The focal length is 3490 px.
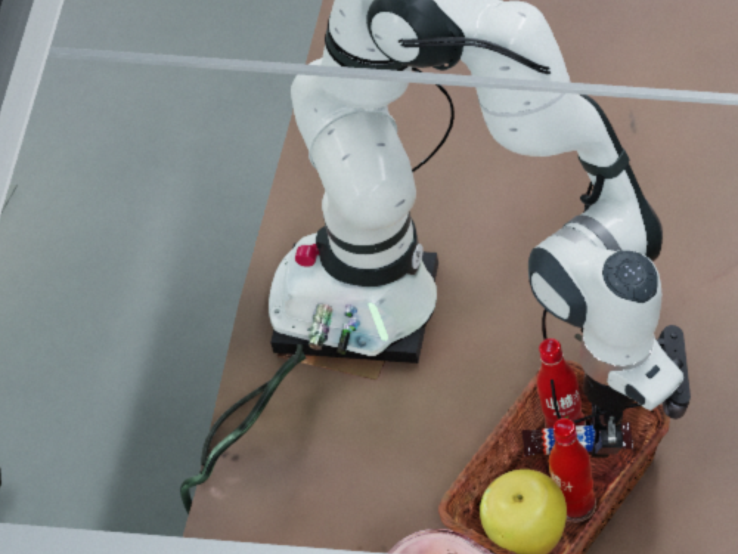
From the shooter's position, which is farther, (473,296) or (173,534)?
(173,534)

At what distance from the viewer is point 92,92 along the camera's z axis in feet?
19.519

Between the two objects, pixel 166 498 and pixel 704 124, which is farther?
pixel 166 498

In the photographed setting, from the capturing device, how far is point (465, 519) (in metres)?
4.473

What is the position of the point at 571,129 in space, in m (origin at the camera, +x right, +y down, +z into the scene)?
(0.242, -0.176, 4.160)

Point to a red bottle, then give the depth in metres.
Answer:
[573,470], 4.355 metres

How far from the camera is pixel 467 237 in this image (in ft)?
15.599

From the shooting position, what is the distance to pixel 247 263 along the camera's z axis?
18.662 feet

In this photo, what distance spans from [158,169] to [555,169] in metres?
1.193

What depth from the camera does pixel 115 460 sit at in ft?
18.015

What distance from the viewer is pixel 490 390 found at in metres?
4.599

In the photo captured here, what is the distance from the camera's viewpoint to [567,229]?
4280mm

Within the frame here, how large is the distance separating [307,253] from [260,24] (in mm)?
1473

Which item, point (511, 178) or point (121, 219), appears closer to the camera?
point (511, 178)

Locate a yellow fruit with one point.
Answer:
(527, 526)

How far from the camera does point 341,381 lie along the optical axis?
4.639m

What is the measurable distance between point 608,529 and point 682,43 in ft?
2.647

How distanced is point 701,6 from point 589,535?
0.930 meters

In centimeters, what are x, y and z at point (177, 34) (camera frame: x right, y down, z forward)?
(-32.8, -41.6, 600.1)
